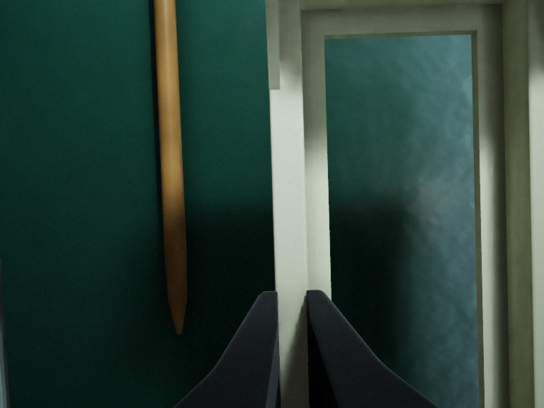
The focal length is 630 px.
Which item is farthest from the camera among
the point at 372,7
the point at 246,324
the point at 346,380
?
the point at 372,7

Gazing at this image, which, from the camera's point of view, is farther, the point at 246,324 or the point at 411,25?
the point at 411,25

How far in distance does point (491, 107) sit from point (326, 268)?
45mm

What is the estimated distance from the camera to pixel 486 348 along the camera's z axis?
126mm

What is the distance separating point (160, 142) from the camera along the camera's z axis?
0.18m

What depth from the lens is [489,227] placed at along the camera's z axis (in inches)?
4.92

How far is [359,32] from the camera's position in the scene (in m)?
0.12

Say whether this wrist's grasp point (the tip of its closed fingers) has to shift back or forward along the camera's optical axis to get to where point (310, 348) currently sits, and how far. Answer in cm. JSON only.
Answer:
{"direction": "back", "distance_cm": 1.7}

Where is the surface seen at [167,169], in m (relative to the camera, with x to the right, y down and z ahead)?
(-0.030, -0.010, 0.182)

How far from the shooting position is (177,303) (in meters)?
0.18

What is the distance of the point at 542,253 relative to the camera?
4.43 inches

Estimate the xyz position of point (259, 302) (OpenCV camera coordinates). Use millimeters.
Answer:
(-2, 17, 107)

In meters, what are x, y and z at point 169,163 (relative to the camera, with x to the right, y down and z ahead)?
(-0.029, -0.012, 0.182)

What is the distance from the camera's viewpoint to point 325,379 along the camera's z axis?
0.08 meters

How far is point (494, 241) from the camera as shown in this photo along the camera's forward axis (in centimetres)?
12.5

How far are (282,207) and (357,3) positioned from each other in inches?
1.67

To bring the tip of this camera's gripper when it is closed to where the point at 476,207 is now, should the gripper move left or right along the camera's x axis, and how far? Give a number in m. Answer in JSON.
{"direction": "right", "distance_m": 0.038}

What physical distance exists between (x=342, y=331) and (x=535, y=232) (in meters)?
0.04

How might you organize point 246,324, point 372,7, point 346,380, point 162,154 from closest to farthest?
point 346,380
point 246,324
point 372,7
point 162,154

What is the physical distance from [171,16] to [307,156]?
7.9cm

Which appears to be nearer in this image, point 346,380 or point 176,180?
point 346,380

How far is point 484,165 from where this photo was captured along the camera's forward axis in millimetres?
125

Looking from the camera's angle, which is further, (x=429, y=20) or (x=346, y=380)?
(x=429, y=20)

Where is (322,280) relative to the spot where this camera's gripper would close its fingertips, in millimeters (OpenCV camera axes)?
(6, -6, 8)

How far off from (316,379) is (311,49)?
65 mm

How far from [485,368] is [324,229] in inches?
1.68

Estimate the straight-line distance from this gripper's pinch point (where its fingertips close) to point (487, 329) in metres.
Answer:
0.04
